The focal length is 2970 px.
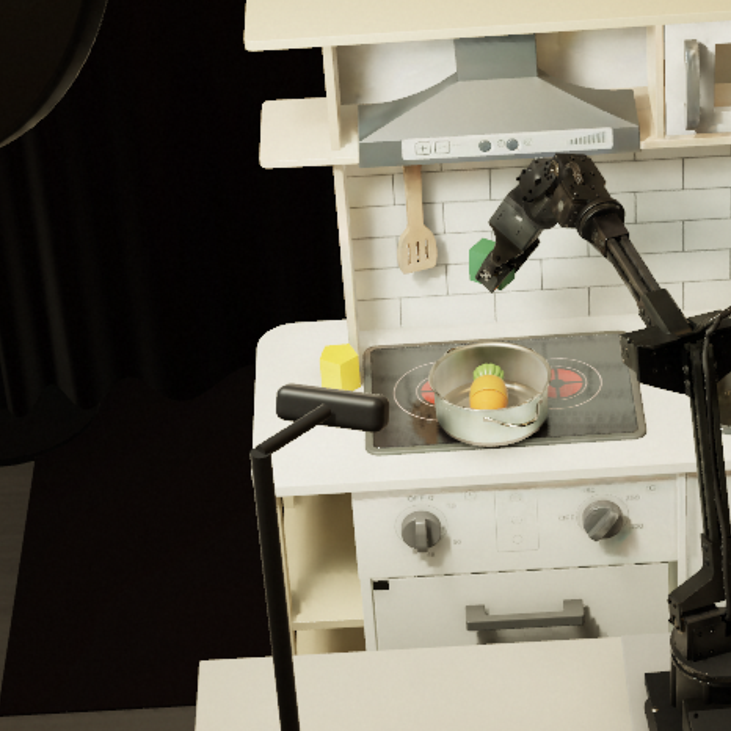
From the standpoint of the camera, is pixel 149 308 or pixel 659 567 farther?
pixel 149 308

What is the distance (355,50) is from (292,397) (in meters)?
0.742

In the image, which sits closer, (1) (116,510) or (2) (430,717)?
(2) (430,717)

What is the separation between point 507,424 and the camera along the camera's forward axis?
2900 mm

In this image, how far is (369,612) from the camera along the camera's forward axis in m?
3.018

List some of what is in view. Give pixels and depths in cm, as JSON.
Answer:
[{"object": "dial knob", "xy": [595, 523], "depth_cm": 293.8}, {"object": "pot", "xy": [529, 383], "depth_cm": 300.5}, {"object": "yellow block", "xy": [342, 367], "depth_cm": 302.0}, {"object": "wooden slotted spatula", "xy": [421, 234], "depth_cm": 304.1}]

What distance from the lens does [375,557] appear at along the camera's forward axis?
2.977m

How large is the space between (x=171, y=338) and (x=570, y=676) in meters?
1.262

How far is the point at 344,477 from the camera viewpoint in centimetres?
292.2

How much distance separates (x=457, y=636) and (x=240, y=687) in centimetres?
28.0

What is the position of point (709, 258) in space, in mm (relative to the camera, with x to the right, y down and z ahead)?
(358, -112, 3092)

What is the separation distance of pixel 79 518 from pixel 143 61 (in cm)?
59.1

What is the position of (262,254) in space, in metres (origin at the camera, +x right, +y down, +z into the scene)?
(-0.137, -0.148, 3.971)

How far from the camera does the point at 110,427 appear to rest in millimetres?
3988

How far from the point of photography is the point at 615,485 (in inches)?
115.31

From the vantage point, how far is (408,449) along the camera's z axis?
2948 millimetres

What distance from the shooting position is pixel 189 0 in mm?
3747

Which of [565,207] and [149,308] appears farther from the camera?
[149,308]
